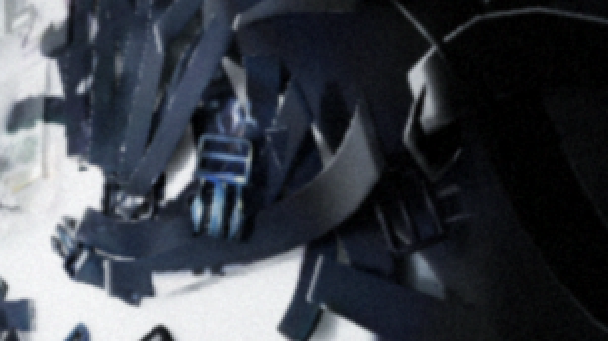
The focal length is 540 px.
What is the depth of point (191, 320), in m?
0.254
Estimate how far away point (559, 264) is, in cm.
11.0
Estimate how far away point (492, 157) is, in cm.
11.2
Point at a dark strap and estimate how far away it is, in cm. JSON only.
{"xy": [337, 205], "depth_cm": 18.4}
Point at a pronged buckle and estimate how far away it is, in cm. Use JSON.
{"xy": [197, 213], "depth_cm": 24.0}
